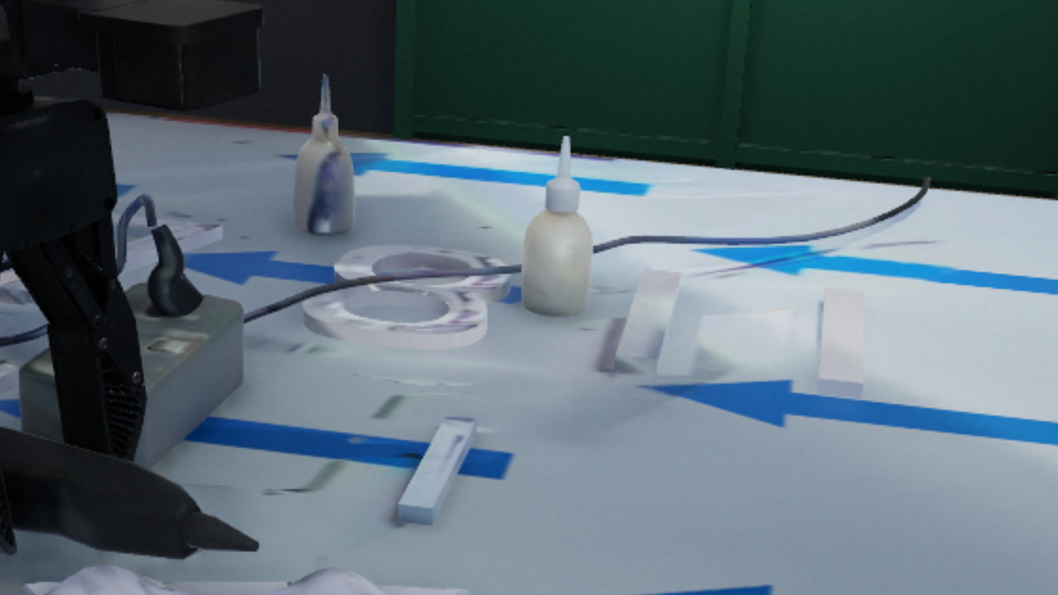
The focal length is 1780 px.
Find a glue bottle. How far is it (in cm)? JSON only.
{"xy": [543, 257], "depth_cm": 103.1}
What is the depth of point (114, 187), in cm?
68.9
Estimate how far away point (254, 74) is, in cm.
60.2
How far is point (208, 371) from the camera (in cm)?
88.5
